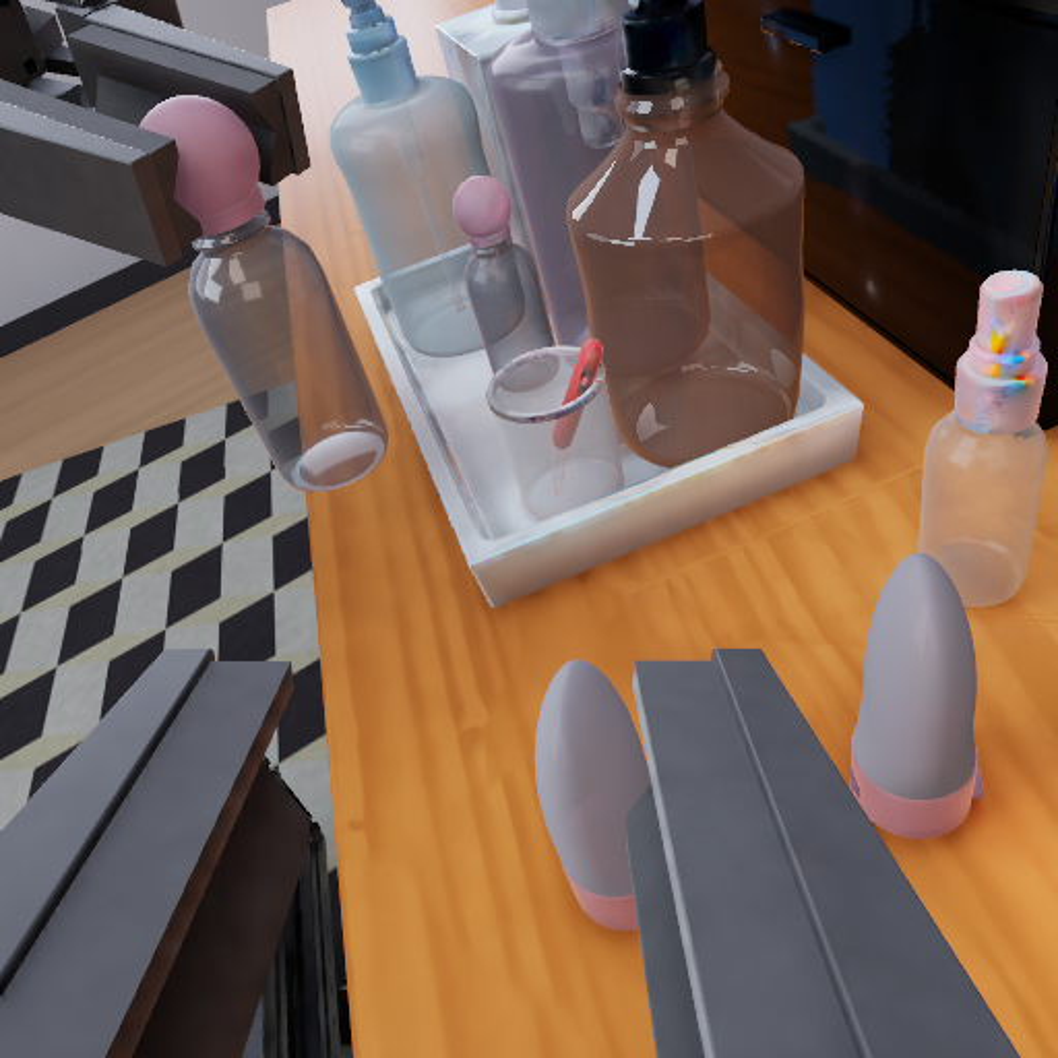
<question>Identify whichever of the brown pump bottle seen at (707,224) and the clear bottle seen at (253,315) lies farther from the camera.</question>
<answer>Looks like the brown pump bottle.</answer>
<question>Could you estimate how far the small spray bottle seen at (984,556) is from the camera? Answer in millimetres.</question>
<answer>278mm or so.</answer>
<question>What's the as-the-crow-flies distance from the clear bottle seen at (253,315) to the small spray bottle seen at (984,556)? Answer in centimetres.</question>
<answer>It comes to 22.0cm.</answer>
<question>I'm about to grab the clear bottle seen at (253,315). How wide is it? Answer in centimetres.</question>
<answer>Close to 3.1cm.</answer>
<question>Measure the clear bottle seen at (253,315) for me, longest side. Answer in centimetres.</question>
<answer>Best guess, 6.8cm.</answer>
